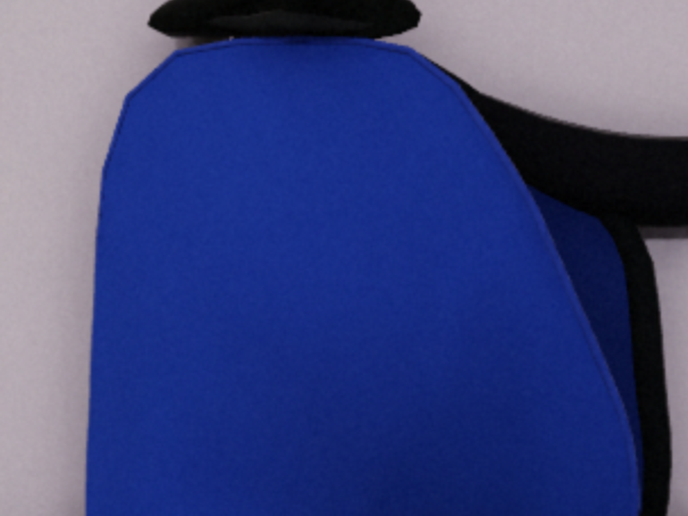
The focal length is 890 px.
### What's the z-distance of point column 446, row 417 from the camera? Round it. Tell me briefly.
Maybe 5 in.

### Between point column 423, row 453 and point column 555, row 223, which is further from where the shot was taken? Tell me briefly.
It's point column 555, row 223.

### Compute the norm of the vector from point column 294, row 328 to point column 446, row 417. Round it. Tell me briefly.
Around 1 in, point to point.

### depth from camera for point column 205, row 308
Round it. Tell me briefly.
Point column 205, row 308 sits about 5 in away.

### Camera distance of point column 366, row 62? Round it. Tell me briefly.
I'd estimate 5 in.

